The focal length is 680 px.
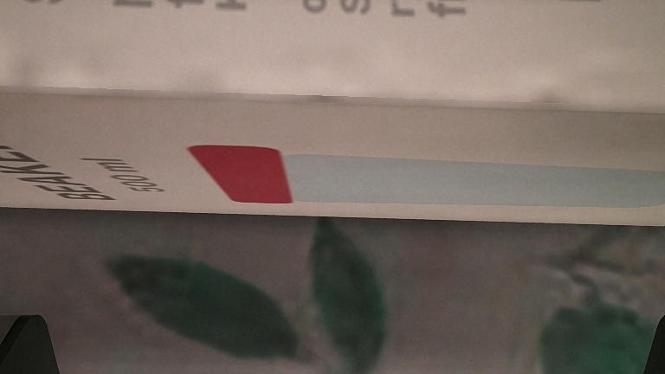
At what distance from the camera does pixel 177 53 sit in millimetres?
66

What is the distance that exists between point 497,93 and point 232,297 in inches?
4.04

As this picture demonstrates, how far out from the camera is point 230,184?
0.381 feet

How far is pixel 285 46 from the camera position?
0.067m

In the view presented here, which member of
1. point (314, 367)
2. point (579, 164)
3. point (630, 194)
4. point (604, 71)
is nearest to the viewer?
point (604, 71)

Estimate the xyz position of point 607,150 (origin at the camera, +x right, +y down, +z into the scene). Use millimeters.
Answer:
(34, -5, 83)

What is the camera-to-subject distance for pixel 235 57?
66 millimetres

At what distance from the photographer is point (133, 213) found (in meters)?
0.158

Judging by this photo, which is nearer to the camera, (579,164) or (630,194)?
(579,164)

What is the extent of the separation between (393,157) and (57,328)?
0.329ft

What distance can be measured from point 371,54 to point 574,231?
109 mm

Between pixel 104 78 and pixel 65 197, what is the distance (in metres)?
0.080

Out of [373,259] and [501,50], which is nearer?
[501,50]

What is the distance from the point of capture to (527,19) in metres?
0.068

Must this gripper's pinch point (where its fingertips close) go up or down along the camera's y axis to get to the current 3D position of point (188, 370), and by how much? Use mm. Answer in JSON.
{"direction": "down", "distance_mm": 19}

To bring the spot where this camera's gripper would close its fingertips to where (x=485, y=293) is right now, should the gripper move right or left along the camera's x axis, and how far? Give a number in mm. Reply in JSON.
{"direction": "right", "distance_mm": 33}

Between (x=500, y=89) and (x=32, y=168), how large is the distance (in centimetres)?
7.5

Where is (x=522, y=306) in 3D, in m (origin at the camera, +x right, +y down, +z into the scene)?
(0.044, 0.028, 0.156)

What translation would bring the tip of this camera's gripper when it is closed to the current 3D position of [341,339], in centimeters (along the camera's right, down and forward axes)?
(-0.1, 1.2, 5.1)

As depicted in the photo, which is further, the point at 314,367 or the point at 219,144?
the point at 314,367

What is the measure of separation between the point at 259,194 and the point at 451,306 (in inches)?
2.23

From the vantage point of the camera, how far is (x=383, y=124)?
7.4cm

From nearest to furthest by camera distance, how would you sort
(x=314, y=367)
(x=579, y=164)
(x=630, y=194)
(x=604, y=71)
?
(x=604, y=71) → (x=579, y=164) → (x=630, y=194) → (x=314, y=367)

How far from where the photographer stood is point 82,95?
0.066 m

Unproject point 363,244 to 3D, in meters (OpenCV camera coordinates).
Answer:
(0.007, 0.013, 0.158)

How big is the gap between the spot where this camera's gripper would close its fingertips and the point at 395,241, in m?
0.057

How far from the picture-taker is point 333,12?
2.66 inches
